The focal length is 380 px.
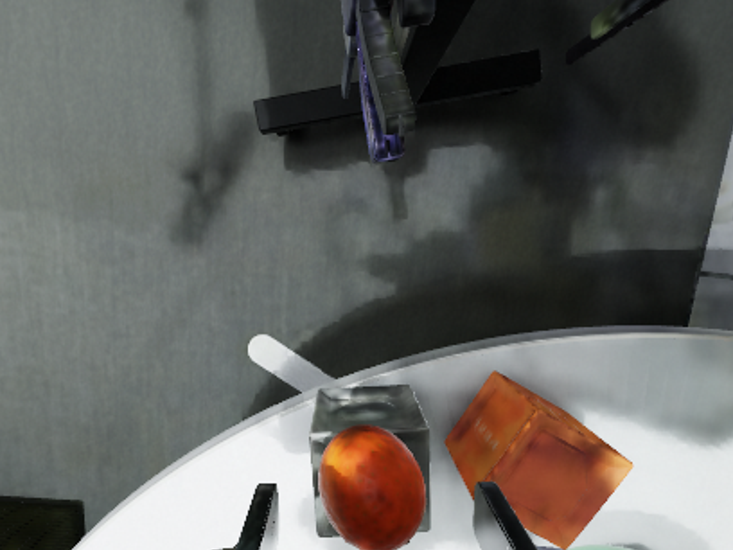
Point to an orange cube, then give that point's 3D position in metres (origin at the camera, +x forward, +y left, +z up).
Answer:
(559, 502), at (0.179, -0.090, -0.109)

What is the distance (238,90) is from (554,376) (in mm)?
911

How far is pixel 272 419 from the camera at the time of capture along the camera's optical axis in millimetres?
219

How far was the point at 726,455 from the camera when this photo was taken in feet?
0.79

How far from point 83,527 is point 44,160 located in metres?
0.99

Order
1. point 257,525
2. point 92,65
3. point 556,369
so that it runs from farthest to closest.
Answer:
point 92,65, point 556,369, point 257,525

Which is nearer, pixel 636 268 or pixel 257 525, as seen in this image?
pixel 257 525

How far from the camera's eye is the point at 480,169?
94.7 centimetres

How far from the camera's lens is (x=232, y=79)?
34.96 inches

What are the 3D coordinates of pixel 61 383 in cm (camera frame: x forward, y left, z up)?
(92.2, 80.7, -29.2)

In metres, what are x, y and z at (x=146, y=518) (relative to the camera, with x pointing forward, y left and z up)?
(0.220, 0.141, -0.156)

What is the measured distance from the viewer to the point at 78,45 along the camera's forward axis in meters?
0.86

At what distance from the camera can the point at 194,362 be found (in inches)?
37.08

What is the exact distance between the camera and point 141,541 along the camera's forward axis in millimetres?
221

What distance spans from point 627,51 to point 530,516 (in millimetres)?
1093

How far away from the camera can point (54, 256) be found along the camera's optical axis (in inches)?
35.14

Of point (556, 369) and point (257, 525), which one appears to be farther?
point (556, 369)

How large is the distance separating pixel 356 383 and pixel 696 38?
1181 mm
